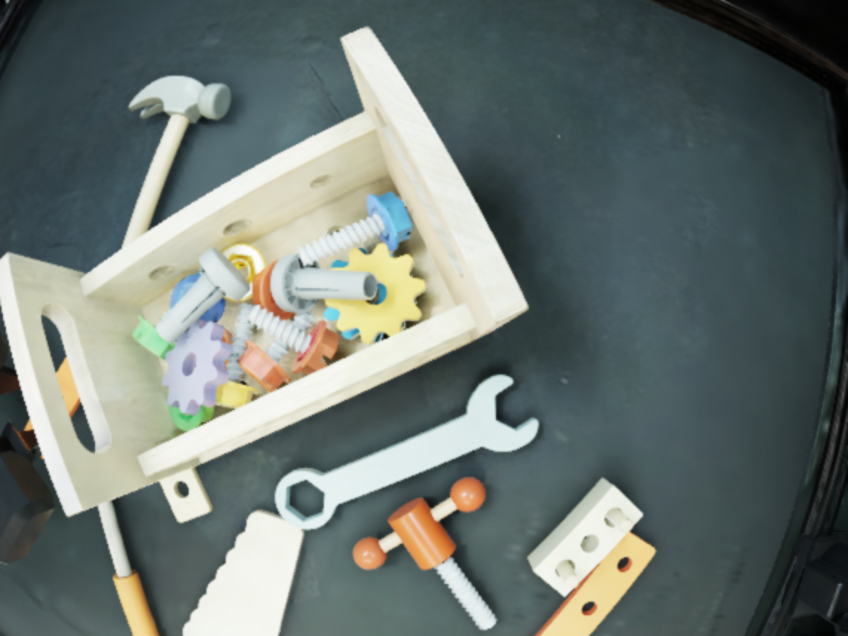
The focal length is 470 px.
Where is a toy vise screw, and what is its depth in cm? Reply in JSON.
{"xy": [440, 547], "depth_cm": 24.9}
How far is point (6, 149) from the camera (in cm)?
32.9
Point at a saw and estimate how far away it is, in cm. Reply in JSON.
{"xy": [227, 608], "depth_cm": 28.5}
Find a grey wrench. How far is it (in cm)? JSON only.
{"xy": [481, 430], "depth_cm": 26.0}
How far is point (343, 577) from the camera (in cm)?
28.0
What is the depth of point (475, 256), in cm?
14.6
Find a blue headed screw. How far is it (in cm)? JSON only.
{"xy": [400, 226], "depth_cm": 24.1}
